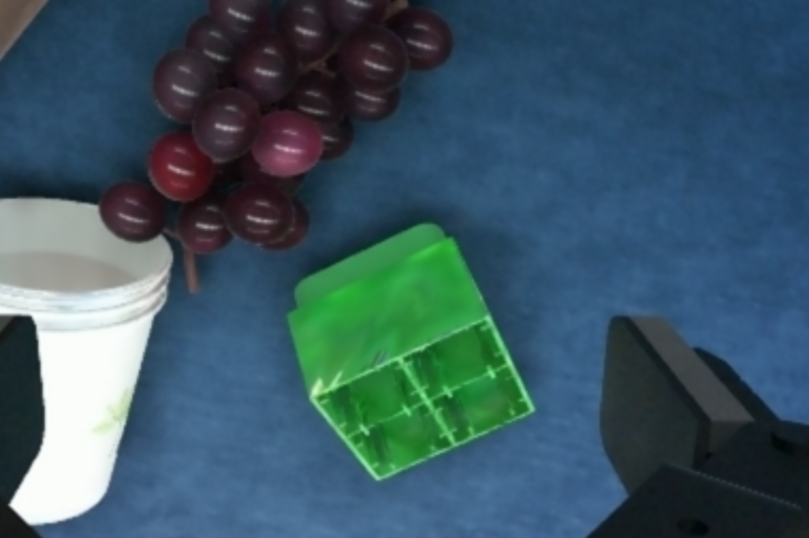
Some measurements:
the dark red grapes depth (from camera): 0.312 metres
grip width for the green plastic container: 0.062 metres
